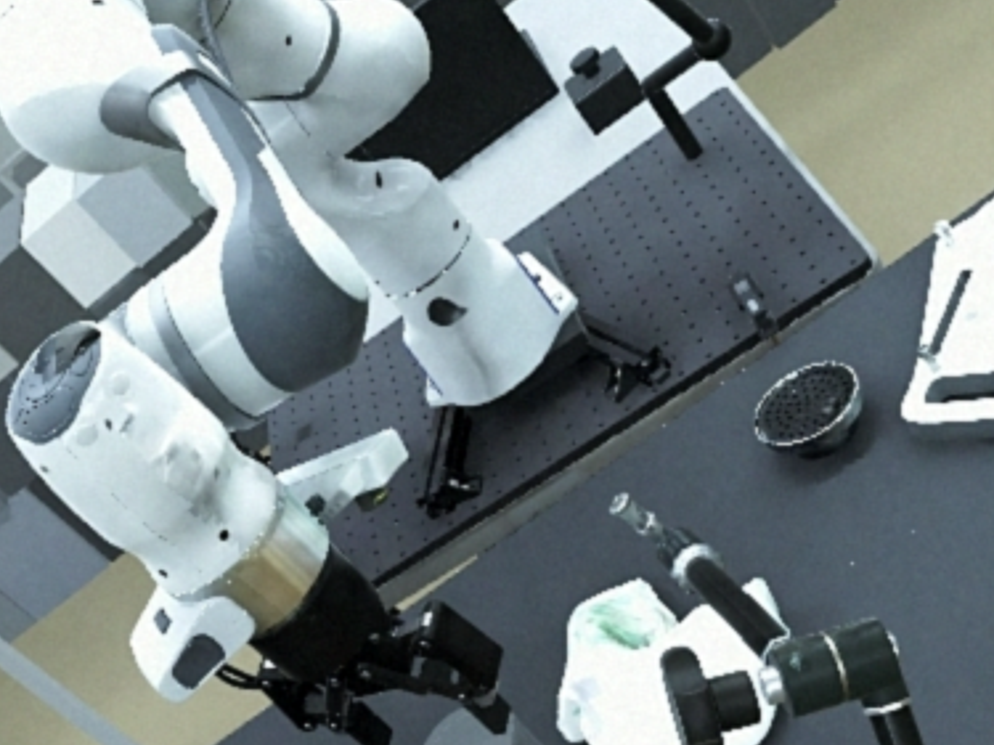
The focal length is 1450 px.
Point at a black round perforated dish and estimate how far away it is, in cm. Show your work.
Location: (830, 391)
Opposite edges: (774, 450), (853, 371)
Span in pixels = sqrt((853 - 774)^2 + (450 - 371)^2) = 112 px
Actual span ≈ 9.1 cm
Depth = focal length * actual span / span in pixels = 1450 * 9.1 / 112 = 117.8 cm
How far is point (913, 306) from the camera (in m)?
1.24
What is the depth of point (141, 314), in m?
0.79
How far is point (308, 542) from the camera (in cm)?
78.4
